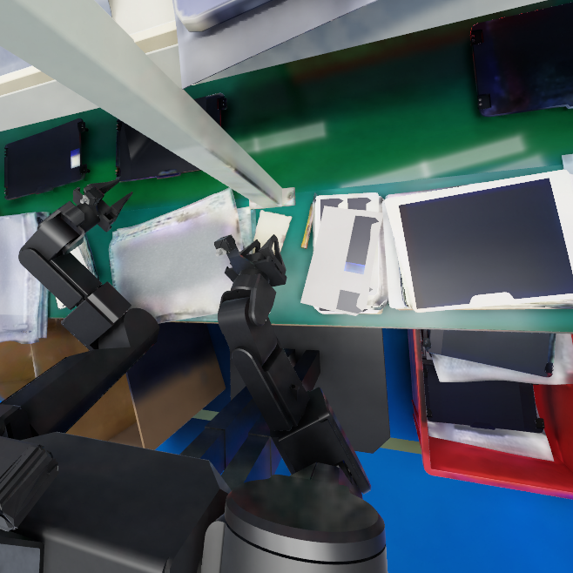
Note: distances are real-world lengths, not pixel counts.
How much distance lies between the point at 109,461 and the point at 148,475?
0.171ft

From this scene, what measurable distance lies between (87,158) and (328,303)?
2.694ft

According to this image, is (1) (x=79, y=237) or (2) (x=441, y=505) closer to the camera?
(1) (x=79, y=237)

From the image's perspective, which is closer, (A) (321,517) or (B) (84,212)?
(A) (321,517)

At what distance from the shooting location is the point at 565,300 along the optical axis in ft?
1.886

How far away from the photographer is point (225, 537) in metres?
0.259

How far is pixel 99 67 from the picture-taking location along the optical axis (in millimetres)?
189

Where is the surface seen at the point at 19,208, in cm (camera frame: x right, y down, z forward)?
(-87.8, -26.8, 91.0)

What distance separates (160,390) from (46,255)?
29.57 inches

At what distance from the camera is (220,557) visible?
0.850ft

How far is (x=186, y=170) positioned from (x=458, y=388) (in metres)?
1.171

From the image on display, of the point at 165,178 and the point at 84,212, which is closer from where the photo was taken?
the point at 84,212

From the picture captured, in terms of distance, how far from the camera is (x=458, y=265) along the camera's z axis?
0.596 metres

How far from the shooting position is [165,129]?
0.956ft

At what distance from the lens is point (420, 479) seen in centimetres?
149.0

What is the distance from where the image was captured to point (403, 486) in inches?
59.32

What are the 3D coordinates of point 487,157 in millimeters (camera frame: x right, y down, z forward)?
(385, -267, 622)
